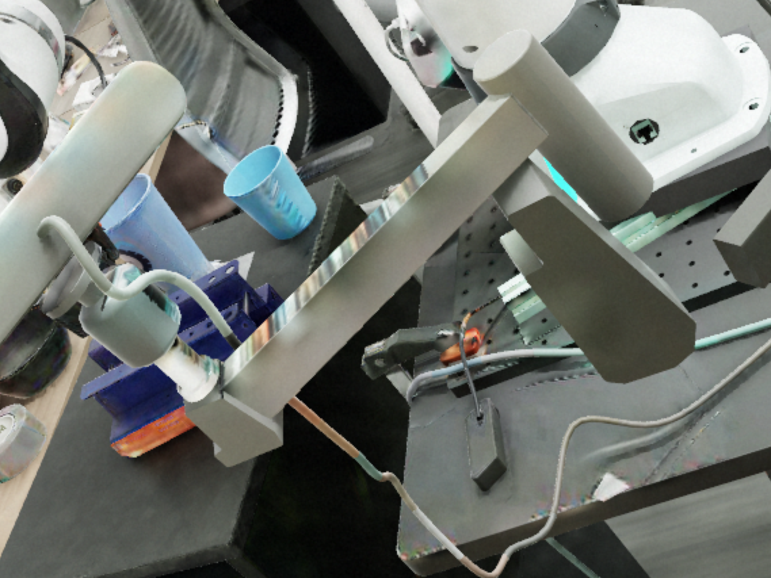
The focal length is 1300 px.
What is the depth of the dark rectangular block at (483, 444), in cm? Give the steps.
True size ≈ 2.8 cm
Endpoints: (467, 446), (503, 442)
Size in the image = sqrt((503 - 467)^2 + (446 - 442)^2) = 36 px
Distance = focal length * true size / size in the image = 1300 * 2.8 / 36 = 101.1 cm
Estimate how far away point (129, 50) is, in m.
2.422
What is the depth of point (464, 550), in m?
0.945
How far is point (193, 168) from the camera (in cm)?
297.9
